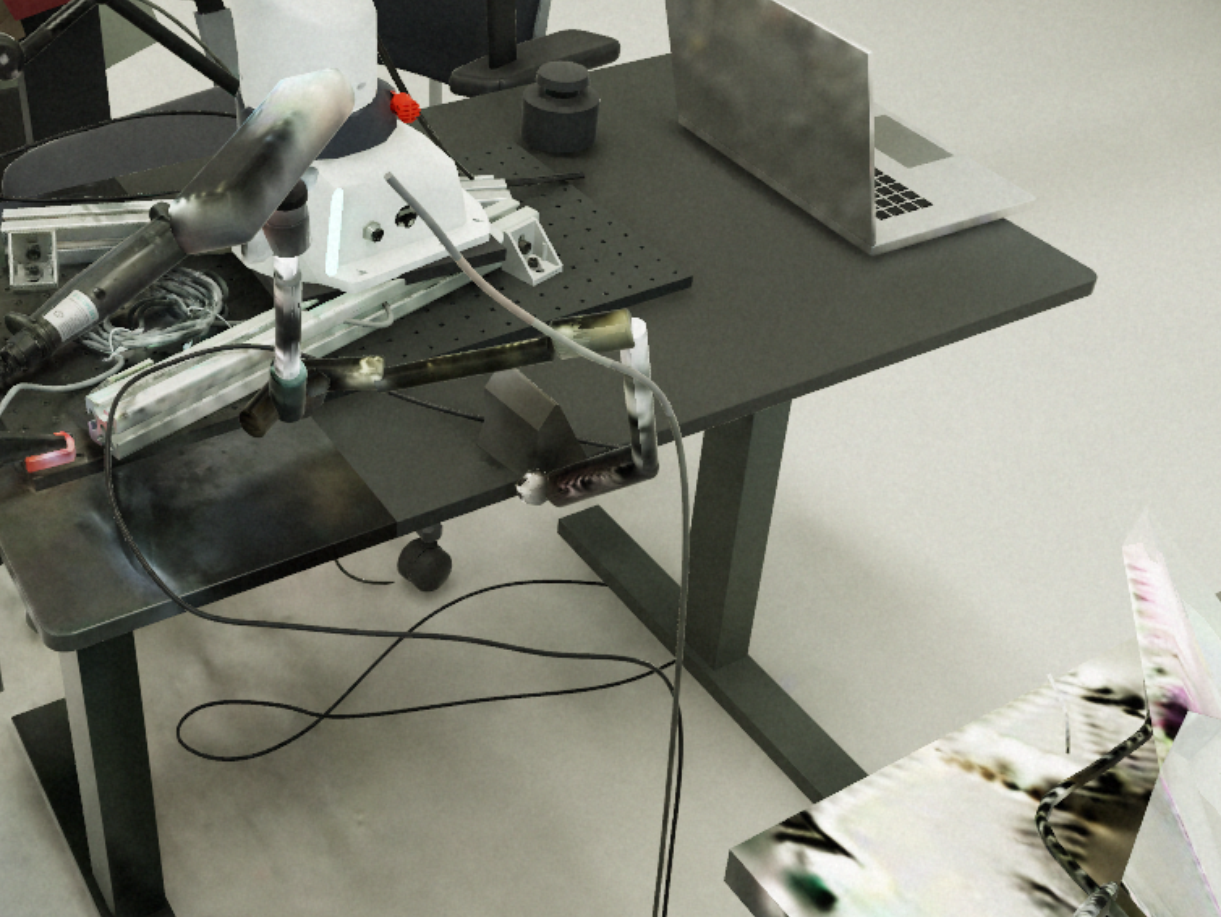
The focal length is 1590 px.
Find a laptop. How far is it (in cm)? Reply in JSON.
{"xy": [794, 80], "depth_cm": 144.6}
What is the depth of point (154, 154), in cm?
198.8
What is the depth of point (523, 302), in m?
1.375
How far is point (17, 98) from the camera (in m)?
2.820
